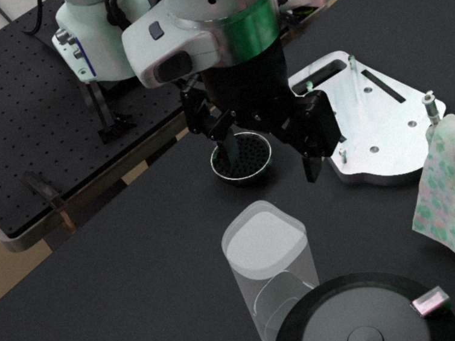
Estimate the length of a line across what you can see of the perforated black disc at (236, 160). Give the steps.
Physical span ≈ 8.4 cm
Endpoints: (218, 173), (265, 141)
Span in the image = √((265 − 218)² + (173 − 141)²) = 57 px
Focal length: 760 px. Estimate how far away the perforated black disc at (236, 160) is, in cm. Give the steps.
Depth = focal length × physical span ÷ span in the image = 760 × 8.4 ÷ 57 = 112.0 cm
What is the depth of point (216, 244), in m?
1.048
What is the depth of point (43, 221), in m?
1.144
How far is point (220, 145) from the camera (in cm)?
74.9
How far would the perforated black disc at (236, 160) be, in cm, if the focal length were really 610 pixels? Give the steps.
Depth = focal length × physical span ÷ span in the image = 610 × 8.4 ÷ 57 = 89.9 cm
